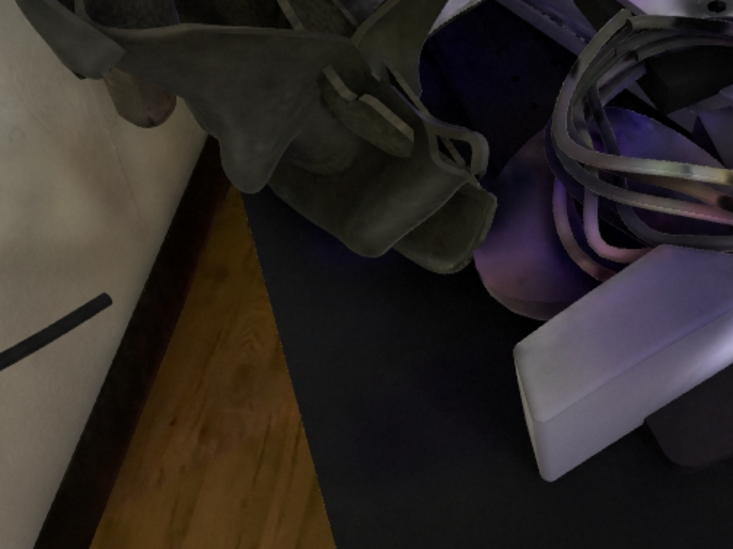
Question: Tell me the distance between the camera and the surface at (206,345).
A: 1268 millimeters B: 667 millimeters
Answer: A

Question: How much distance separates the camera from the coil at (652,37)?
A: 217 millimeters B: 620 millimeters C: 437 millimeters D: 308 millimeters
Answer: D

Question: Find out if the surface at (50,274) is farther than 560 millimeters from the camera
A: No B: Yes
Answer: B

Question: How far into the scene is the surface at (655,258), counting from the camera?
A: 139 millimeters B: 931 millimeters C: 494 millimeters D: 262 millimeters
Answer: D

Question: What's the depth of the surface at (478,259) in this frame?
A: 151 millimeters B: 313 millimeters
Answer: B

